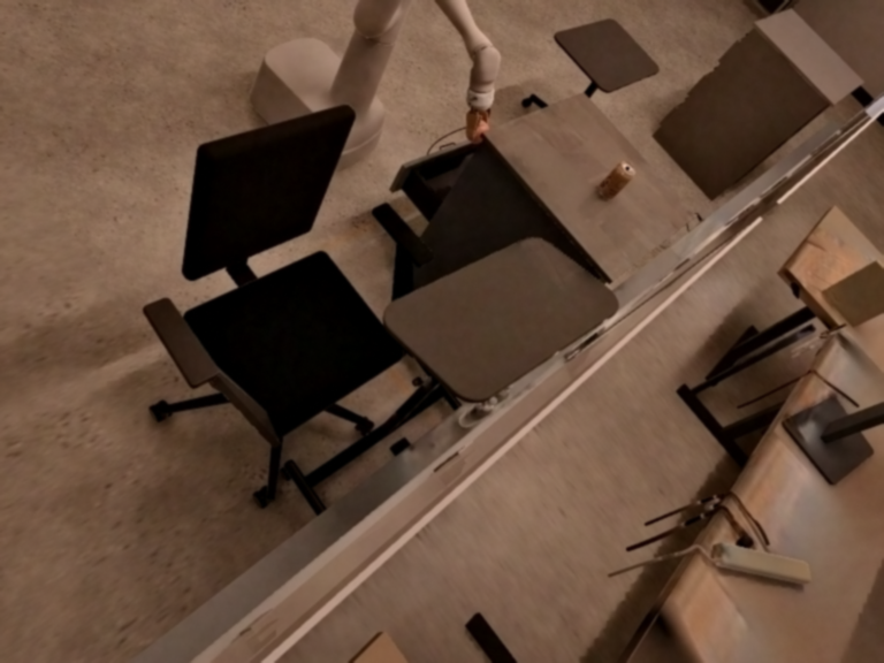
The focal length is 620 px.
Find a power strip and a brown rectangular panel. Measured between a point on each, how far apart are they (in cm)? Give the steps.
Power strip: pixel (791, 573), depth ≈ 171.3 cm
Brown rectangular panel: pixel (852, 291), depth ≈ 247.4 cm
Offset across the image ≈ 107.4 cm
Depth offset = 247.4 − 171.3 = 76.1 cm
Distance = √(offset across the image² + depth offset²) = √(107.4² + 76.1²) = 131.6 cm
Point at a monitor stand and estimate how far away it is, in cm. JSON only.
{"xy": [824, 443], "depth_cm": 208.3}
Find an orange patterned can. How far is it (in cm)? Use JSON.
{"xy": [623, 172], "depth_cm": 195.3}
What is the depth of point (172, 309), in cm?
143.5
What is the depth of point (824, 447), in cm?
207.5
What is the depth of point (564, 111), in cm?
219.0
